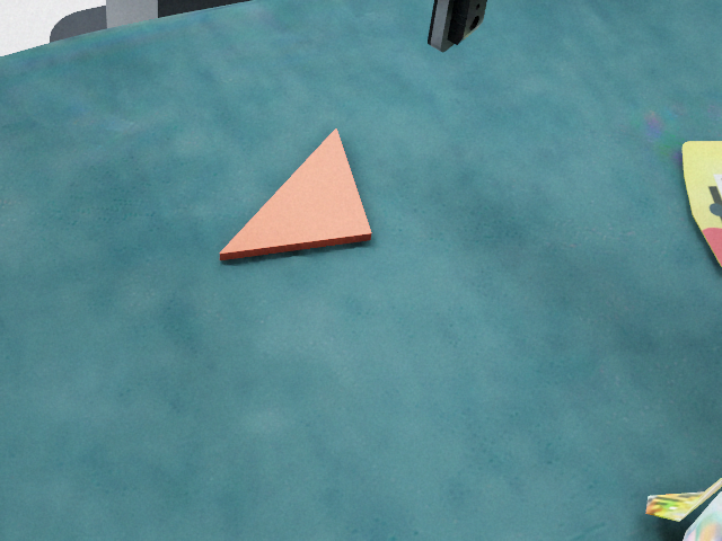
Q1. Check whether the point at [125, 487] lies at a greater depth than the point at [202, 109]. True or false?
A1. false

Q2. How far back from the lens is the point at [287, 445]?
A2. From the lens, the point at [287, 445] is about 57.7 centimeters away.

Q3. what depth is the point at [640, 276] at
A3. The distance between the lens and the point at [640, 276] is 65.6 centimeters.

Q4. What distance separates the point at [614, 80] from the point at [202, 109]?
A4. A string stretched from the point at [614, 80] to the point at [202, 109] would measure 21.7 centimeters.

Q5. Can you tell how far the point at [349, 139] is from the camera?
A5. The image puts the point at [349, 139] at a depth of 69.7 centimeters.

